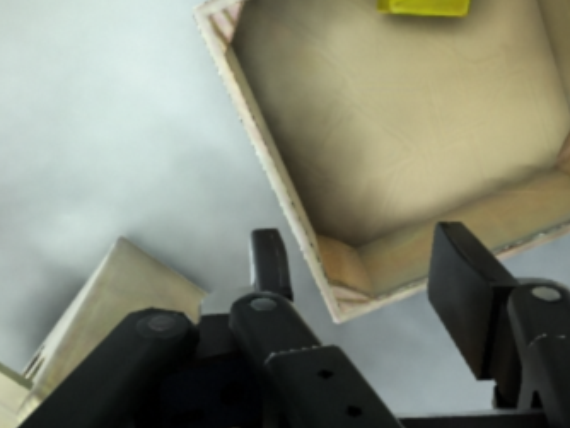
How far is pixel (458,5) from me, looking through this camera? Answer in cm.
Roughly 26.4 centimetres from the viewpoint.
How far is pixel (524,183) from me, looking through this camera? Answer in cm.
Roughly 31.1 centimetres from the viewpoint.
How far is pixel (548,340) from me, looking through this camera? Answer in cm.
Roughly 10.4 centimetres from the viewpoint.
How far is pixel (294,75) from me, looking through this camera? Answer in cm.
Roughly 29.6 centimetres from the viewpoint.
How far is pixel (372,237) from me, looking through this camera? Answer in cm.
Roughly 32.0 centimetres from the viewpoint.
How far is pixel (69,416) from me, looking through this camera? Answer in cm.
Roughly 9.0 centimetres from the viewpoint.
